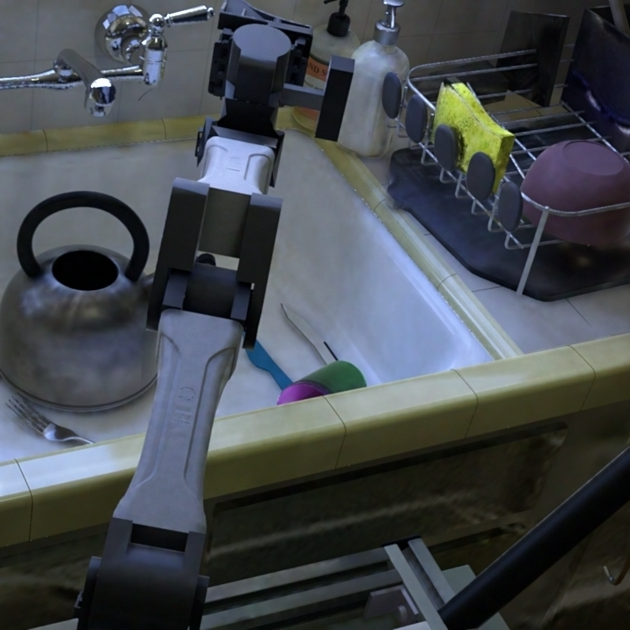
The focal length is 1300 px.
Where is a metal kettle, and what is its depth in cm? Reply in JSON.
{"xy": [81, 366], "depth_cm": 141.0}
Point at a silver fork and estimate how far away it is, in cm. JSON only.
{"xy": [60, 433], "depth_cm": 141.7}
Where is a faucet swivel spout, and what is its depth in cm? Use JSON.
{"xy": [101, 91], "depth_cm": 125.5}
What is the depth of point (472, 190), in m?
1.449
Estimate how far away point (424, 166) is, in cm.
163.0
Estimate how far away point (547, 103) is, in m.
1.693
